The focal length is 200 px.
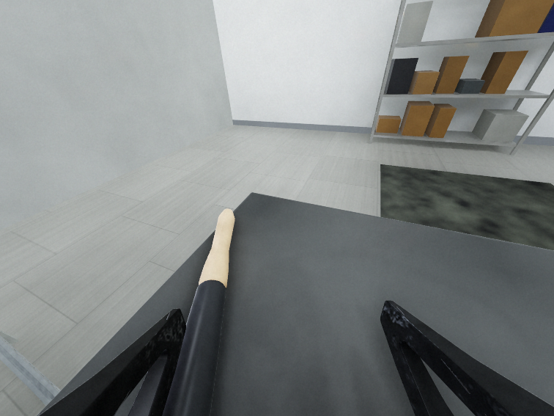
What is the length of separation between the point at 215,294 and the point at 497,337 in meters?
0.165

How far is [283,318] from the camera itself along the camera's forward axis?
0.124 meters

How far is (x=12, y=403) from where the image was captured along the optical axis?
2.169 feet

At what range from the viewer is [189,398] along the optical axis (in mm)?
80

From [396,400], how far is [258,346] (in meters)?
0.071

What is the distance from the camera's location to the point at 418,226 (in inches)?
7.33

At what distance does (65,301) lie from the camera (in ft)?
3.121

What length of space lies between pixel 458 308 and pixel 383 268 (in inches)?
1.80

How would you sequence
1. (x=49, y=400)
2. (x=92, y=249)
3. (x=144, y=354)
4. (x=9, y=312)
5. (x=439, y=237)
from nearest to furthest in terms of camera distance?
(x=144, y=354) → (x=439, y=237) → (x=49, y=400) → (x=9, y=312) → (x=92, y=249)

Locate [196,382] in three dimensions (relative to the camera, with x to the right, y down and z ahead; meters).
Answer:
(-0.035, 0.076, 0.085)

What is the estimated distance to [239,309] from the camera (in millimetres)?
130

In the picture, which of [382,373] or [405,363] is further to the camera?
[382,373]

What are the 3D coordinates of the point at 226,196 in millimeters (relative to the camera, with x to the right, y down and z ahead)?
(-426, -88, 1655)

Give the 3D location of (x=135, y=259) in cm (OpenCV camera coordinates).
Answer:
(-83.3, 30.4, 114.8)

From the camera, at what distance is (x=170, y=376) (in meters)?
0.080

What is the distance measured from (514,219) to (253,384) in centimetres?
196.6

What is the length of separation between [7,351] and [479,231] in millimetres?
2244

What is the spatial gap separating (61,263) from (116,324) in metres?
0.652

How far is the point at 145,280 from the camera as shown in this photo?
1028mm

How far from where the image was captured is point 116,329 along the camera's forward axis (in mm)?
837

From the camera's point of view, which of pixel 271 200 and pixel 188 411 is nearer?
pixel 188 411

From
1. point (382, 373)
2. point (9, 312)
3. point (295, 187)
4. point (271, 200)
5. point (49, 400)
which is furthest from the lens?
point (295, 187)

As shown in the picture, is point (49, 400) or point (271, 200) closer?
point (271, 200)
